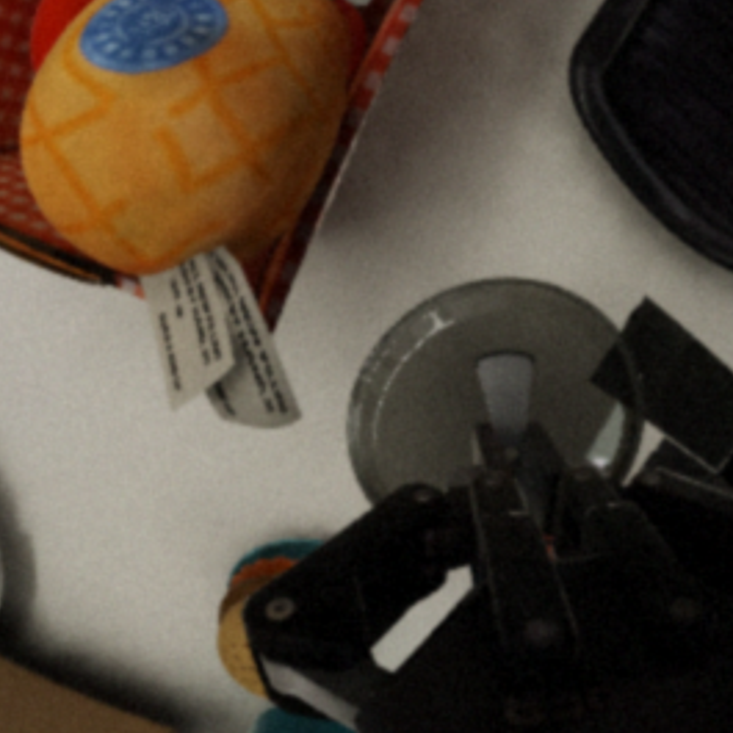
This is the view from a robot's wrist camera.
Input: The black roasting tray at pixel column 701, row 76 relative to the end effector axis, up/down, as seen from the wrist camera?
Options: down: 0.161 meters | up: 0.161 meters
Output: up: 0.161 meters
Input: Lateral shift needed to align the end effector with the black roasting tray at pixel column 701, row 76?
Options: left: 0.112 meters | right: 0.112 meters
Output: right: 0.112 meters
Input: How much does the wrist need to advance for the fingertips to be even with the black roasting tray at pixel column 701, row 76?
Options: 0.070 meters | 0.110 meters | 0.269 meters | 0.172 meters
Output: 0.070 meters
